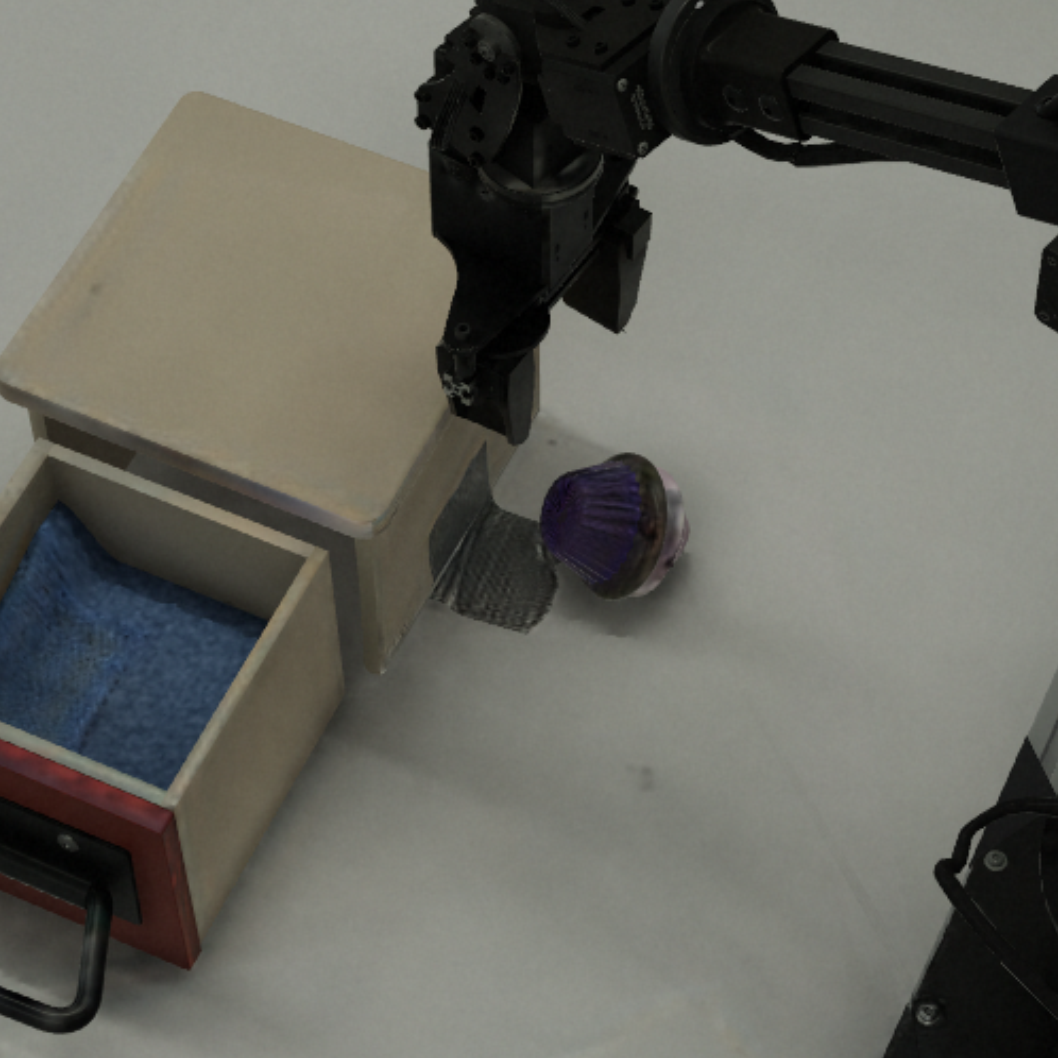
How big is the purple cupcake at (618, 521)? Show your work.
Real size ~ 5.0 cm
Opposite edges: (567, 472), (669, 569)
Apparent size = sqrt((669 - 567)**2 + (569 - 472)**2) = 141 px
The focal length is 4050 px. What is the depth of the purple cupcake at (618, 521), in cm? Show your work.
Distance from the camera = focal length * real size / apparent size = 4050 * 5.0 / 141 = 143.6 cm
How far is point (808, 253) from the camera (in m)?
1.547
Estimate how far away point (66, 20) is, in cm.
163.3
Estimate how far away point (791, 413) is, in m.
1.501
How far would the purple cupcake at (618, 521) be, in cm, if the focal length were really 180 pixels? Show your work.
Distance from the camera = focal length * real size / apparent size = 180 * 5.0 / 141 = 6.4 cm
